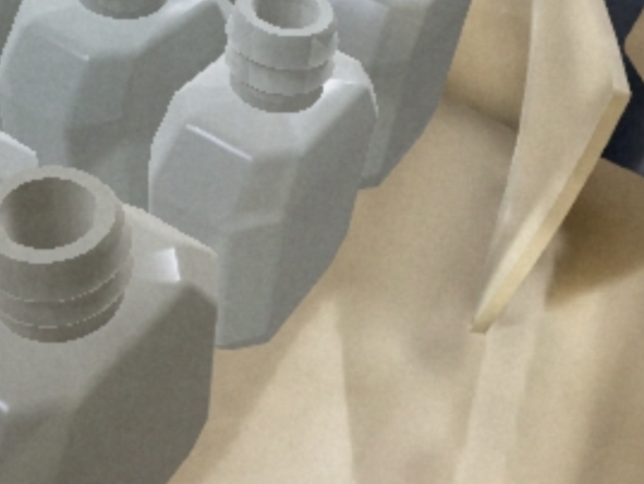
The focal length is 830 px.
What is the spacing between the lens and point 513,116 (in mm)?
159

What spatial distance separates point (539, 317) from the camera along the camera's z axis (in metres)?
0.13

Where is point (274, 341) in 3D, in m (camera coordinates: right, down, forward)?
(-0.007, 0.014, 0.123)

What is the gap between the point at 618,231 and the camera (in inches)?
5.46

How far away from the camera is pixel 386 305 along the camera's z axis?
0.426ft

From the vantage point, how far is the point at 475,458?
11.1cm

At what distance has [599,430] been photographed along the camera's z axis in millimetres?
112

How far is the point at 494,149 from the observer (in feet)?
0.52

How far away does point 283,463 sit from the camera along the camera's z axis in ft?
0.36

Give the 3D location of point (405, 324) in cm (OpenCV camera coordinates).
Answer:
(1.3, 1.3, 12.8)

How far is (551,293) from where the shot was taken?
0.13 meters
